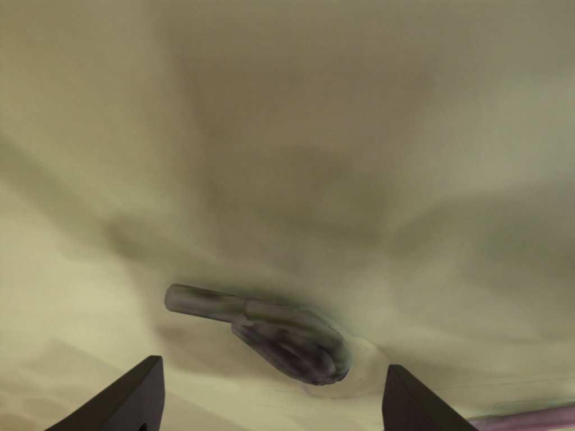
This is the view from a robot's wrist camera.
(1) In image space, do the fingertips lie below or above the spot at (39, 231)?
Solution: In the image, the fingertips are below the spot at (39, 231).
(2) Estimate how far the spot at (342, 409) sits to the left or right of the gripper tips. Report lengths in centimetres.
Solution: 2 centimetres right to line up with the spot at (342, 409).
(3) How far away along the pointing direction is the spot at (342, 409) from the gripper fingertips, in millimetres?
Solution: 37 millimetres in the pointing direction.
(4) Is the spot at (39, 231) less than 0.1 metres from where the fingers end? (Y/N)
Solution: Y.
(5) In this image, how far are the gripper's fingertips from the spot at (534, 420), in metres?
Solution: Roughly 0.08 metres.
